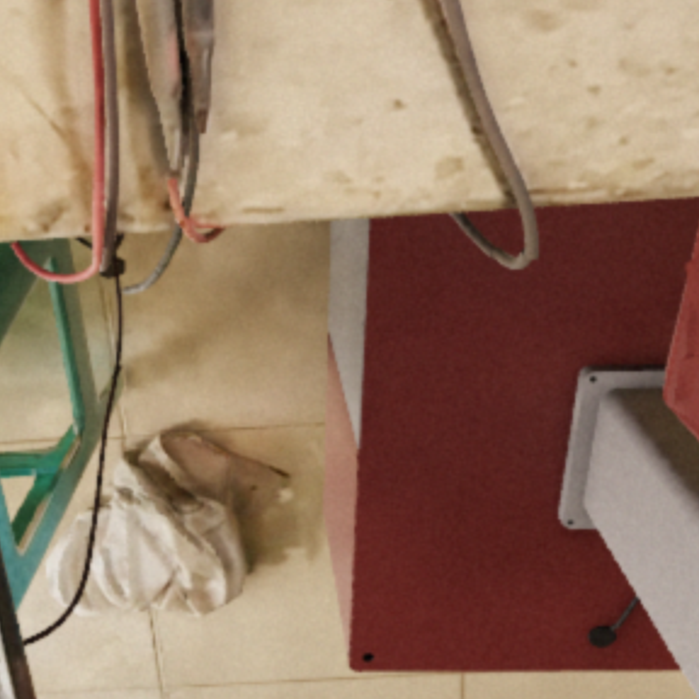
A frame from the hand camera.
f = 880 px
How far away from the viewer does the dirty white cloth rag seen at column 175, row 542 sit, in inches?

Looks like 48.7 in.

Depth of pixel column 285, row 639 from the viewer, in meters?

Its depth is about 1.405 m.

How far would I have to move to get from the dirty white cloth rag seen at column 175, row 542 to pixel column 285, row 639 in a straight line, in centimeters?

About 27.8 cm.

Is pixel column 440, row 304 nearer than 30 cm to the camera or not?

No

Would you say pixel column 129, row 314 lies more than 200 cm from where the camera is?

No

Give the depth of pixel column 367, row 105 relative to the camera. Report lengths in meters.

0.322 m or so.

